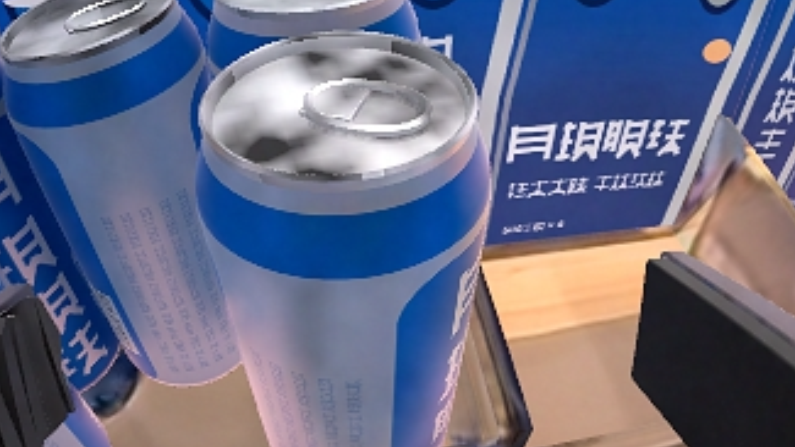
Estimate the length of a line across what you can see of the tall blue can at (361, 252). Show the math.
Physical size ≈ 5.5 cm
Opposite edges: (210, 252), (481, 252)
Size in the image = 481 − 210 = 271 px
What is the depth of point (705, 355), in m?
0.064
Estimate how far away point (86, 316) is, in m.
0.240
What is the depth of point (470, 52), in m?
0.221
